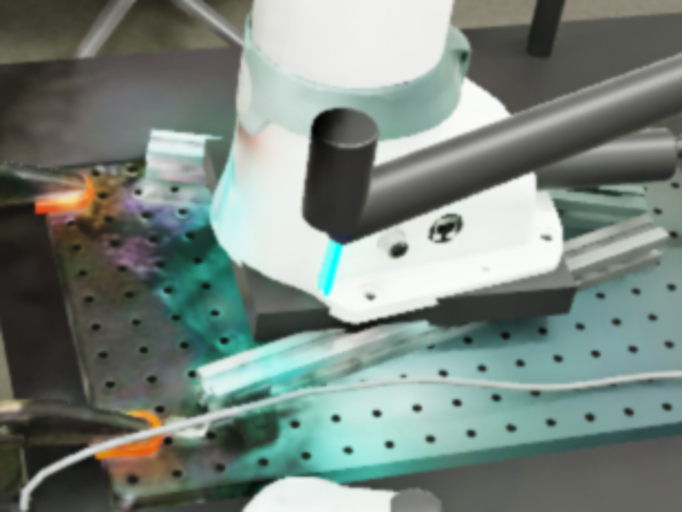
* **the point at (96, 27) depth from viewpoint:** 96.0 inches
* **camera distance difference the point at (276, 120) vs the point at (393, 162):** 16.8 inches
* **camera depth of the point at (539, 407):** 35.9 inches
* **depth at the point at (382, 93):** 32.6 inches
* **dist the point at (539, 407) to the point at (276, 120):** 9.4 inches
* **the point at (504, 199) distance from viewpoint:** 35.9 inches
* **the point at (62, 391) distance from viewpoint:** 35.1 inches
